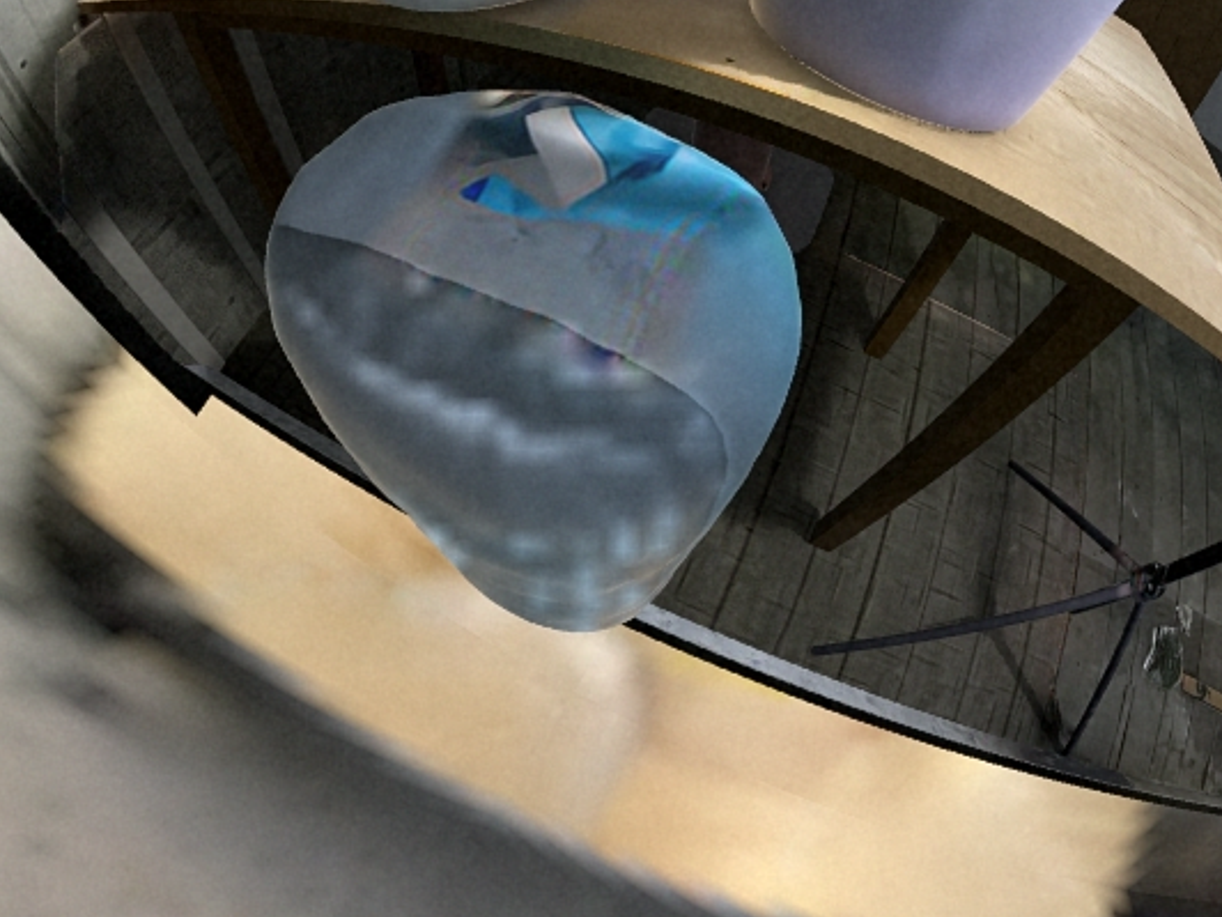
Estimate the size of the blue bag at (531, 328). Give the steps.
Real size ≈ 24.9 cm
Edge pixels: (376, 484), (707, 154)
Size in the image = √((707 - 376)² + (484 - 154)²) = 467 px
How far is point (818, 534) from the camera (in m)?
0.86
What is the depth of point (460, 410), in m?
0.24
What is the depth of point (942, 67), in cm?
23.6
